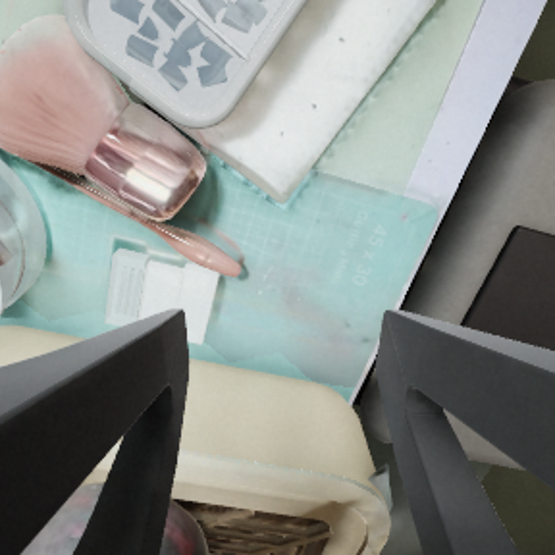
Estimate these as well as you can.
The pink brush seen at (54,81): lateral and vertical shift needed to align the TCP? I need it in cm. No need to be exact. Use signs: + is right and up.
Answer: -7, 5
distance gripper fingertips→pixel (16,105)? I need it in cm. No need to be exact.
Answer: 12
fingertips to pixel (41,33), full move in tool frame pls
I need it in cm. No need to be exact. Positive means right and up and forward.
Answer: -7, 6, 8
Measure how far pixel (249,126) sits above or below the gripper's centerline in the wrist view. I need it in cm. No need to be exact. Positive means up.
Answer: 3
